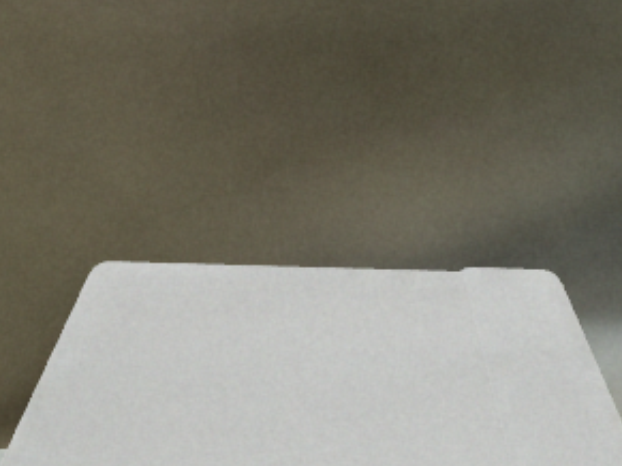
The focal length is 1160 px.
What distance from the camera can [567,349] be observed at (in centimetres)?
14.6

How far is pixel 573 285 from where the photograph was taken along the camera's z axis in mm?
248

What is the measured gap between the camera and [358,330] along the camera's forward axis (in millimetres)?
150

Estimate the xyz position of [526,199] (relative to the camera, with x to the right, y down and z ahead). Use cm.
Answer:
(4.4, -0.7, 24.0)

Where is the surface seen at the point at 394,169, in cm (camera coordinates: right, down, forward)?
(1.7, -1.3, 23.7)

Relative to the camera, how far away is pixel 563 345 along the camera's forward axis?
0.147 metres

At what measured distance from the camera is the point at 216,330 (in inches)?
5.90

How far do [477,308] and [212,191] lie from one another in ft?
0.307

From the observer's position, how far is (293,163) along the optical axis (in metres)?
0.236

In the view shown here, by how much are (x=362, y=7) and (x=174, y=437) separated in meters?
0.119

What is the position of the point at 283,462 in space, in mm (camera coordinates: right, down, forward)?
(-3, 24, 123)

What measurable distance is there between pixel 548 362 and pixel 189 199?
11.2cm

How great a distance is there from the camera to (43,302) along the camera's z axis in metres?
0.246

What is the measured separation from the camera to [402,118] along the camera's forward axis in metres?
0.232

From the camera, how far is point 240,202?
0.782 ft
